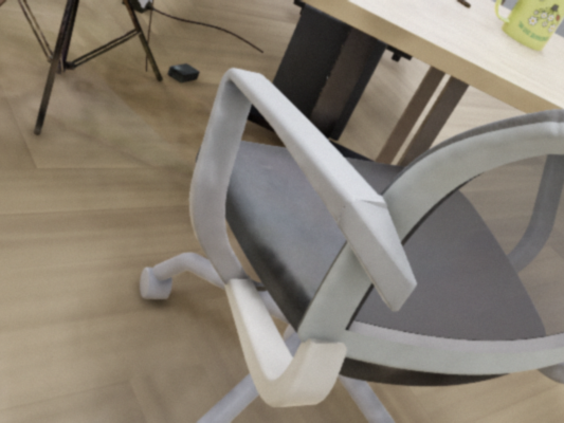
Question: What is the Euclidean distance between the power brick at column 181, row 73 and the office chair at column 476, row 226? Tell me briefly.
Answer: About 152.1 centimeters apart.

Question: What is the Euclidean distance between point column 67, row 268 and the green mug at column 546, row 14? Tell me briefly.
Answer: About 97.8 centimeters apart.

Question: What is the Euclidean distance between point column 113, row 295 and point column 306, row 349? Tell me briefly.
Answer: About 70.1 centimeters apart.

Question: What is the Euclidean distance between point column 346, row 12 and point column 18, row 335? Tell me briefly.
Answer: About 73.7 centimeters apart.

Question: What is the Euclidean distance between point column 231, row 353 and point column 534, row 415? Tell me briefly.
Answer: About 72.6 centimeters apart.

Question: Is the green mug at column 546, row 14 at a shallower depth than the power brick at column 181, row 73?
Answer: yes

